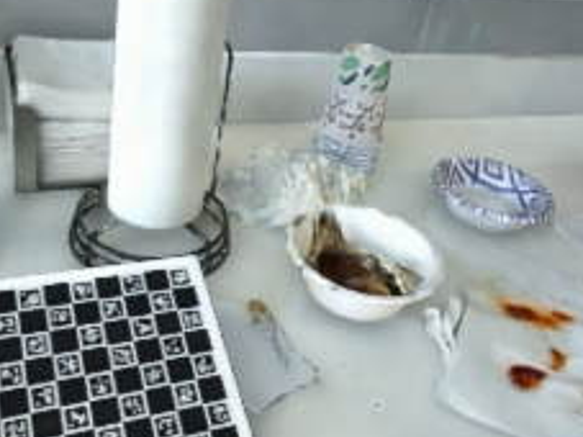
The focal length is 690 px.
Comparing the checkered board @ (44,430) and the paper towel roll @ (173,14), the smaller distance from the camera belongs to the checkered board.
Comparing point (37,19) and the stained white paper @ (561,356), the smaller distance from the camera belongs to the stained white paper @ (561,356).
Comparing point (255,6) and point (152,176), the smaller distance from the camera belongs to point (152,176).
Comparing point (419,170) and point (155,124), the smaller distance from the camera belongs to point (155,124).
Comparing point (268,299) and point (11,29), the smaller distance from the camera belongs to point (268,299).
Straight-line distance, the checkered board @ (44,430) to the paper towel roll @ (173,14): 13 inches.
